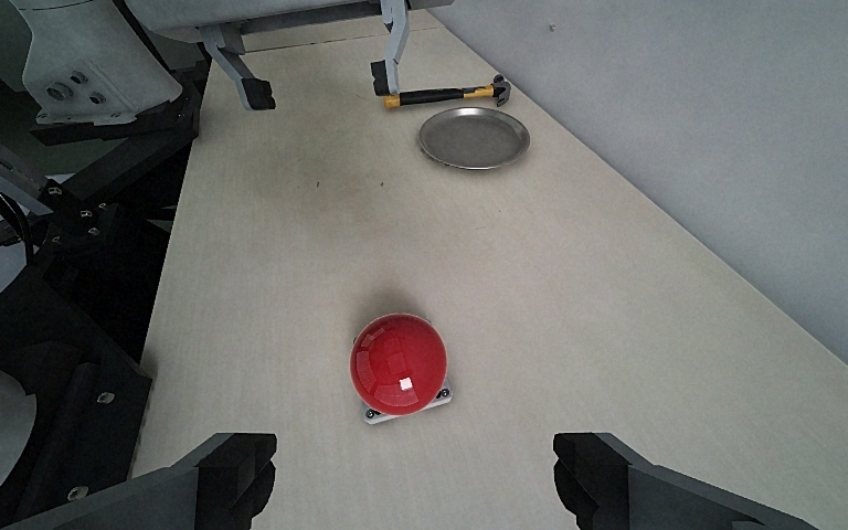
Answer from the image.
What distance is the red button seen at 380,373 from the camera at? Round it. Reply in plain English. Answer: It's 23 cm away.
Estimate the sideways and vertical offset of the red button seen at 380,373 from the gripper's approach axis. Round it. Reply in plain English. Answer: To line the gripper up with the red button seen at 380,373 in its own frame, it should move 3 cm to the left and 2 cm down.
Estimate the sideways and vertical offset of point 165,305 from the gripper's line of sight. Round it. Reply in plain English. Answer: Just 31 cm to the left and 2 cm up.
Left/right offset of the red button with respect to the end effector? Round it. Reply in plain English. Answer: About 3 cm to the left, I think.
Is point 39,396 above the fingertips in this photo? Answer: Yes.
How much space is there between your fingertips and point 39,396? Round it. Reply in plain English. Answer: I'd put it at 36 cm.
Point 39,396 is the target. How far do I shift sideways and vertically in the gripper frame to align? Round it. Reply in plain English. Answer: Aligning the claw with point 39,396 in the gripper's own frame takes 32 cm to the left and 5 cm down.
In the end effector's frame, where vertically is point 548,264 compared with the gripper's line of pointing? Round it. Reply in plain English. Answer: Looks like 8 cm up.
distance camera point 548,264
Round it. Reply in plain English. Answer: Approximately 37 cm.
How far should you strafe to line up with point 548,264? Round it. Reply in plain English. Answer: I'd say 17 cm to the right.
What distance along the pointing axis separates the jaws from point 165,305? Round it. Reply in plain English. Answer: 28 cm forward.
